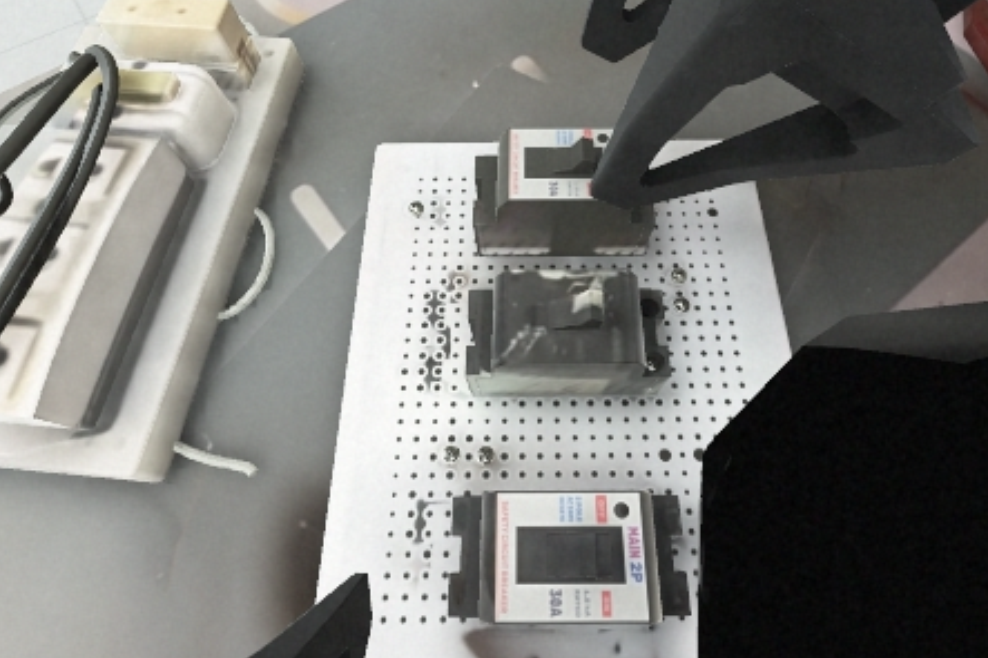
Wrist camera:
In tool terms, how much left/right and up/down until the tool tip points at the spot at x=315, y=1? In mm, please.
left by 127 mm / up by 174 mm

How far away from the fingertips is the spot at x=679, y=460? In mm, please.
about 70 mm

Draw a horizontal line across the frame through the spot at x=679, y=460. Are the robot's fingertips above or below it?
below

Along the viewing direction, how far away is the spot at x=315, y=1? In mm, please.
about 287 mm

